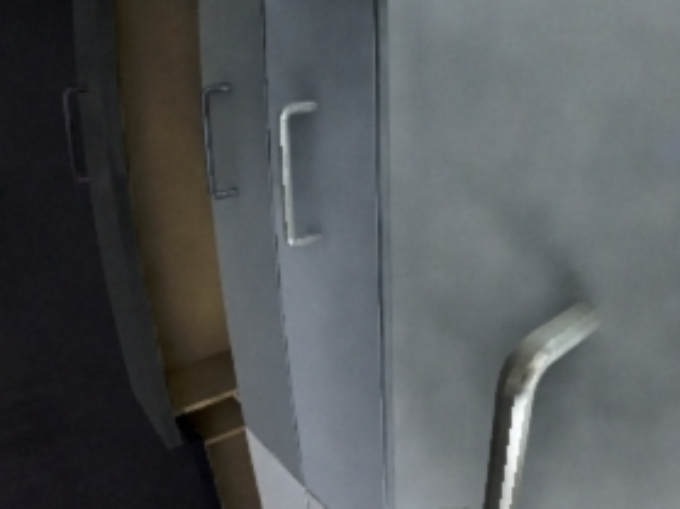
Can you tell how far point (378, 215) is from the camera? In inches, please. 14.7 inches
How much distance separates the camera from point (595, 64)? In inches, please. 4.1 inches
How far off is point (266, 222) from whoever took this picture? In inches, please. 20.1 inches
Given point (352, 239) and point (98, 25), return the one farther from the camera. point (98, 25)
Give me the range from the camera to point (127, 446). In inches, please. 37.3 inches
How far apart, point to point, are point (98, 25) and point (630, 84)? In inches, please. 20.1 inches
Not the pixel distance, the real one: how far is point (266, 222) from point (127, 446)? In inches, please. 25.7 inches
